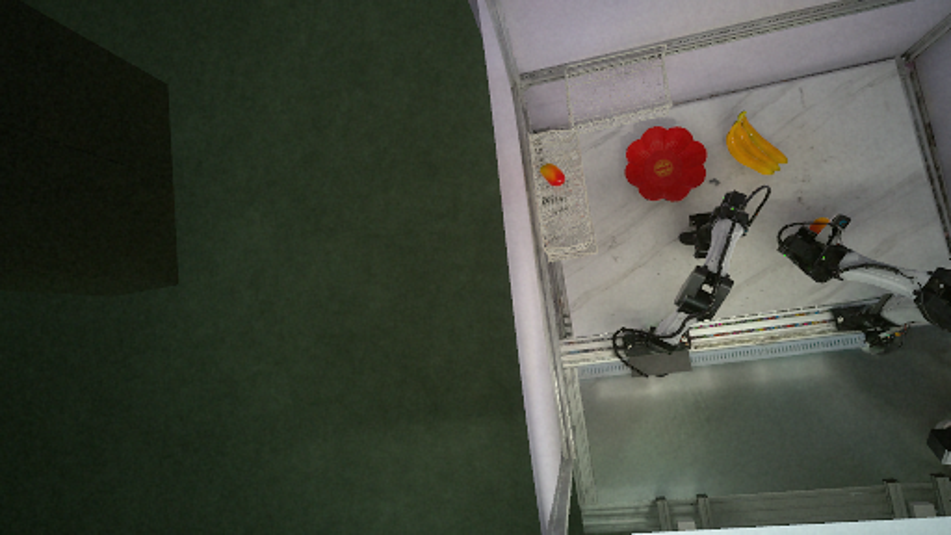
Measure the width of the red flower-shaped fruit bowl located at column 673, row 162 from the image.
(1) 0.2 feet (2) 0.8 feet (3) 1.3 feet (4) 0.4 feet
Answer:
2
